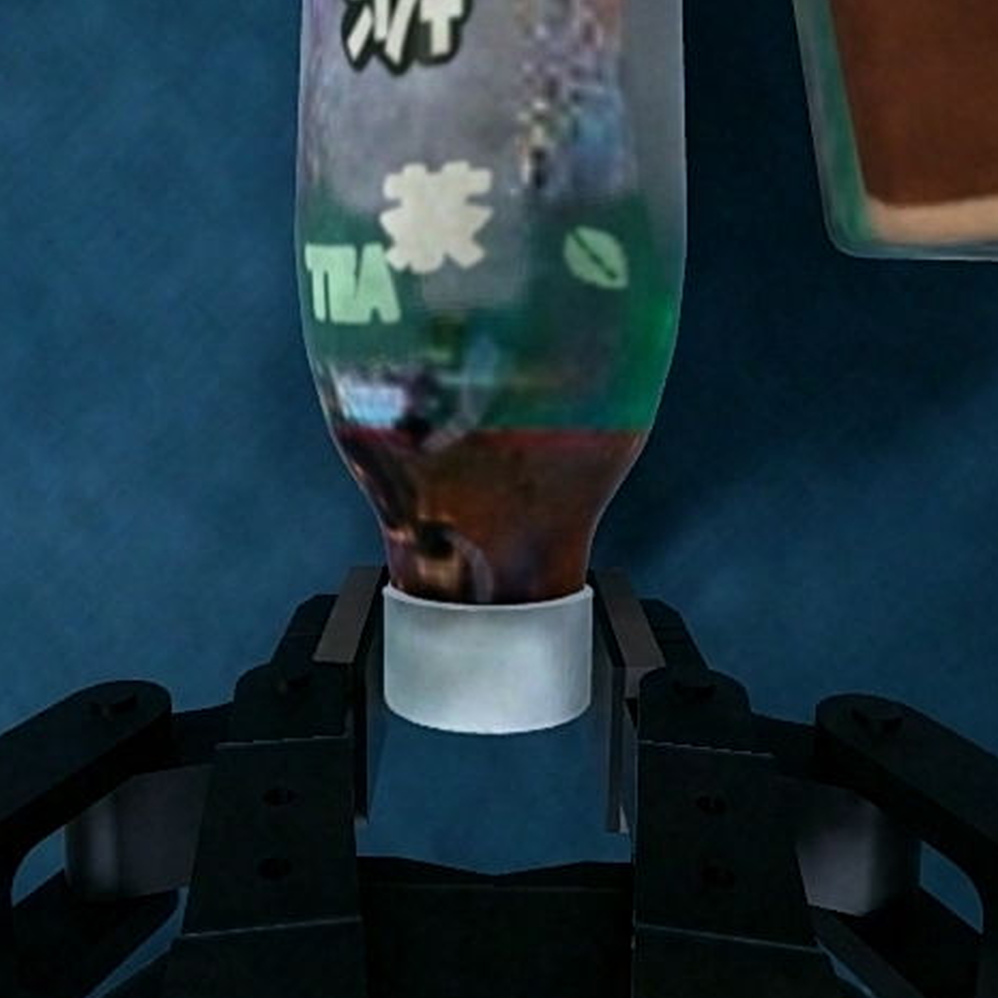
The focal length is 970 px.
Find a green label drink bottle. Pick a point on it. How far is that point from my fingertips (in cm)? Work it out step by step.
Where the fingertips would meet: at (487, 641), depth ≈ 14.9 cm
Green label drink bottle: at (415, 177), depth ≈ 11.7 cm
Ahead = object depth - fingertip depth = 11.7 - 14.9 = -3.2 cm
Right of the fingertips ≈ -1.0 cm
Down from the fingertips ≈ -6.5 cm
Distance = √(ahead² + right² + down²) = √((-3.2)² + (-1.0)² + (-6.5)²) = 7.3 cm
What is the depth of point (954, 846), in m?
0.087
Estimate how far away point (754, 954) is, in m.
0.060
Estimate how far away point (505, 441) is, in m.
0.120
